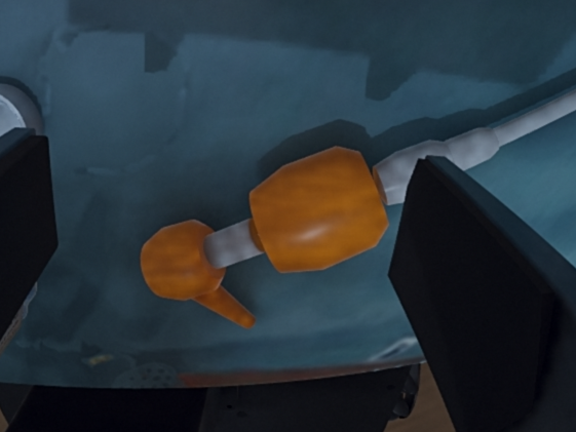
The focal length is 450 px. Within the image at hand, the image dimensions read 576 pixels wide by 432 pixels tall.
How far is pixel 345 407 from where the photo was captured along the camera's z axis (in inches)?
19.51

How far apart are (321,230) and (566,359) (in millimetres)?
88

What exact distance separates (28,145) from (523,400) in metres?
0.077

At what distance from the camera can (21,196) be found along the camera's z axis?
0.190 ft

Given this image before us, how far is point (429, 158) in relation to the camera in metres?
0.076

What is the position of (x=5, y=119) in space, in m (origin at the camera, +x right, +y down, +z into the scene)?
(-0.104, -0.035, 0.140)

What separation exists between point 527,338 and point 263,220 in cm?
9.3

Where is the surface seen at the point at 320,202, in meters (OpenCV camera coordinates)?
(0.009, -0.004, 0.124)

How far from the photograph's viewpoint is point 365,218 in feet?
0.408

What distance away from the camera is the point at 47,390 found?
292 millimetres

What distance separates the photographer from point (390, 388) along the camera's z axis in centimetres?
47.9

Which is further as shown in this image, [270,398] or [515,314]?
[270,398]

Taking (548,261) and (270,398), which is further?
(270,398)

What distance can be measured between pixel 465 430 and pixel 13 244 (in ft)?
0.222

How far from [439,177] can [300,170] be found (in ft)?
0.215

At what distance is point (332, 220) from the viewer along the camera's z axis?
0.408 ft

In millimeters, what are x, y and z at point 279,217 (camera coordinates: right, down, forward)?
(-2, 0, 127)

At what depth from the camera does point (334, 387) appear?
47.6 centimetres

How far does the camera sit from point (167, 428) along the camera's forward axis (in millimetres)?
285
